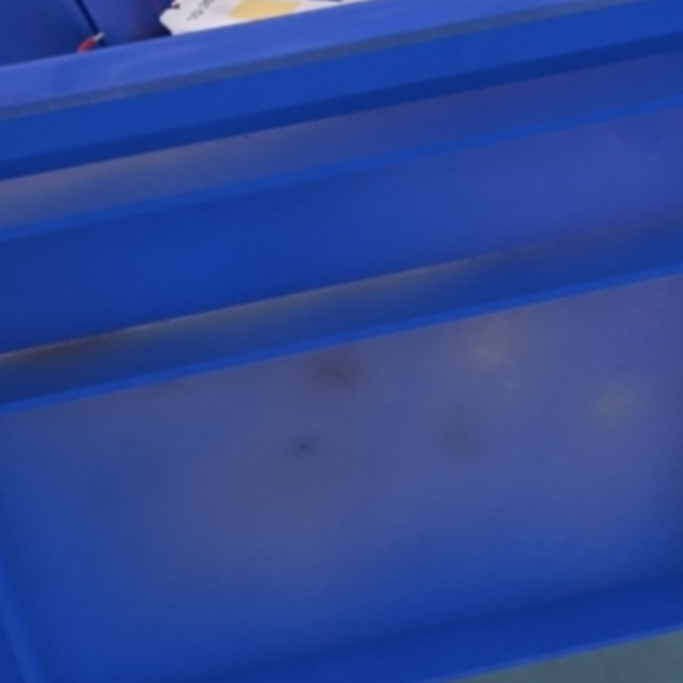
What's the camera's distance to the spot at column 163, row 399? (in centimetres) 39.9
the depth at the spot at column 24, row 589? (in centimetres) 43.2
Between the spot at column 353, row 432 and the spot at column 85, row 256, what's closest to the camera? spot at column 85, row 256
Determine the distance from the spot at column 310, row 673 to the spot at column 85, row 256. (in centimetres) 16.4
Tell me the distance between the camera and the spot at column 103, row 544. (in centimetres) 42.8
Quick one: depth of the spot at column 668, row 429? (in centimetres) 44.7
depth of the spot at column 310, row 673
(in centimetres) 47.0
